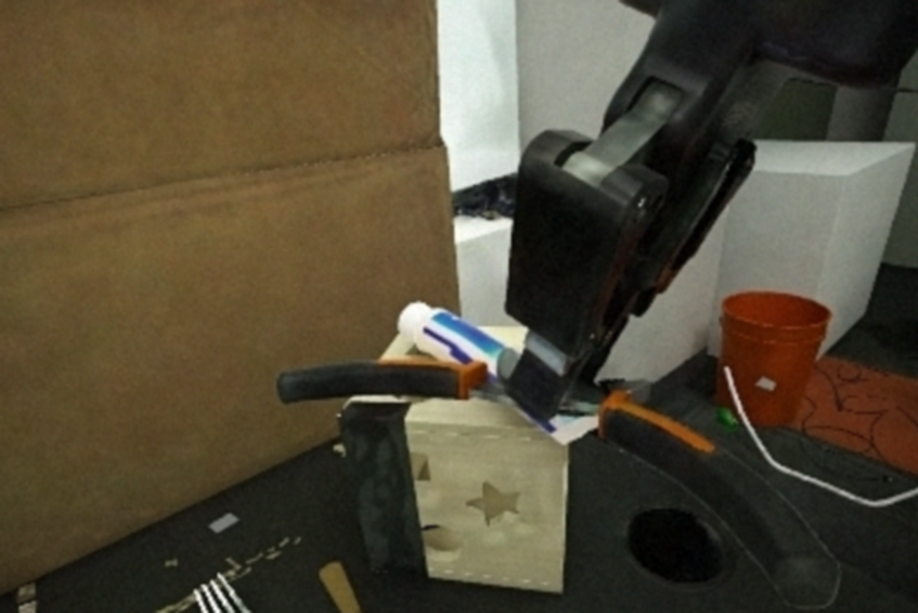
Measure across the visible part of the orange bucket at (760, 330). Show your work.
True size ~ 46.0 cm
Edge pixels: (760, 425), (779, 293)
Size in pixels = sqrt((779 - 760)**2 + (425 - 293)**2) = 133 px
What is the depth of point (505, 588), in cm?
36.0
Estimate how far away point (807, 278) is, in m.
1.759
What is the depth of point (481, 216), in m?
1.340
